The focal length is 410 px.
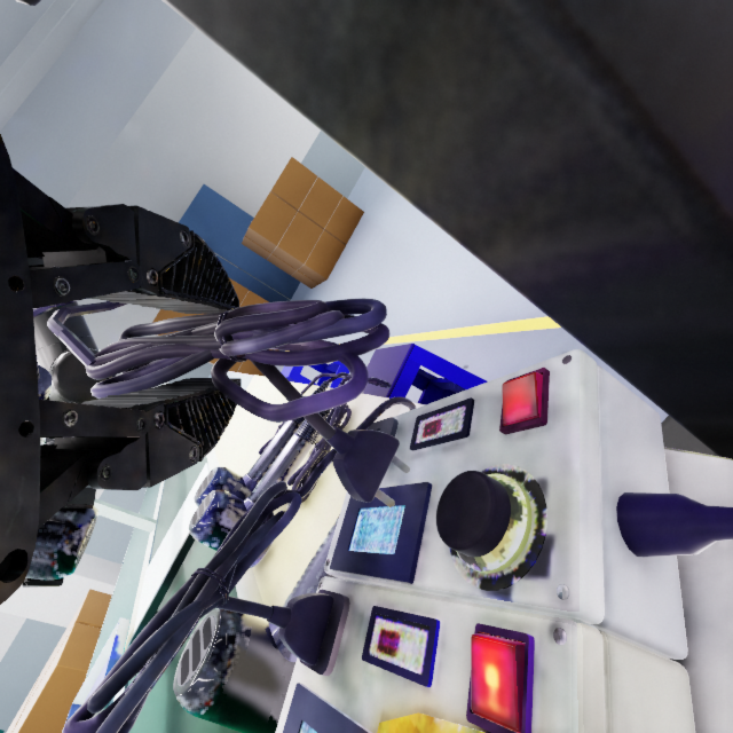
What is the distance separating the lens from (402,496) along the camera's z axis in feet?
0.78

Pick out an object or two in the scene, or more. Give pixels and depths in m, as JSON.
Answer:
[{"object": "dark cable", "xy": [229, 333], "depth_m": 0.164}, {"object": "black power cord", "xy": [217, 577], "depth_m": 0.201}]

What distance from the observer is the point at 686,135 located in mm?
185

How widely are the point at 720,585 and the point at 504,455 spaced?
93 millimetres

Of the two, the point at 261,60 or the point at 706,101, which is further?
the point at 261,60

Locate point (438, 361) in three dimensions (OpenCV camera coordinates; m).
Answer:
(0.216, -0.016, 1.233)

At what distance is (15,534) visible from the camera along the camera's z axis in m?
0.07

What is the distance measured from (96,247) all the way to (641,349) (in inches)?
14.05

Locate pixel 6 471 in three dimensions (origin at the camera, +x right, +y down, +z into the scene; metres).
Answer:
(-0.059, 0.017, 0.067)

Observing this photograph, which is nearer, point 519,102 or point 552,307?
point 519,102

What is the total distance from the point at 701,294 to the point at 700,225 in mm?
55

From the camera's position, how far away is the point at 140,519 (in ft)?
5.39

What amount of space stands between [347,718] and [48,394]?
262mm

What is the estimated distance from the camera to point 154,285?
12.7 cm

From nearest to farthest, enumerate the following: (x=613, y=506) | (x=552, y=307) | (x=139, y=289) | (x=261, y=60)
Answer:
(x=139, y=289) < (x=613, y=506) < (x=261, y=60) < (x=552, y=307)

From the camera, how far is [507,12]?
0.502 ft

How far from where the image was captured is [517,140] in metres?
0.20

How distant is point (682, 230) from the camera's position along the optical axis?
0.668ft
